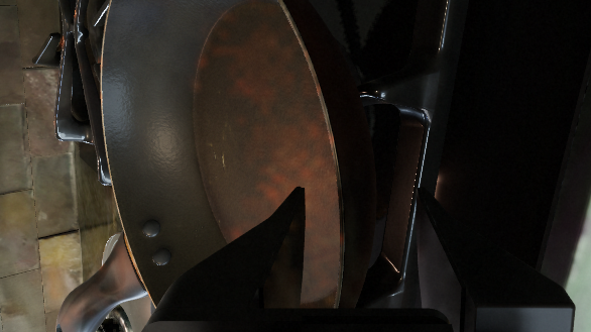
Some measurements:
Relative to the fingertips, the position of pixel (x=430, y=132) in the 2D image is higher.
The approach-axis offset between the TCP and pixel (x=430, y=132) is 0.062 metres.
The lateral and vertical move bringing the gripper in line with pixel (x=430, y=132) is 0.029 metres to the right and 0.009 metres up.
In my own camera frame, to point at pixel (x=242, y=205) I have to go down.
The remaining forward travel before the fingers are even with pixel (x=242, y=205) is 0.110 metres.
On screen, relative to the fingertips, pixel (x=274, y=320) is lower.
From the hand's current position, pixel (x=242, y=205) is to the left.
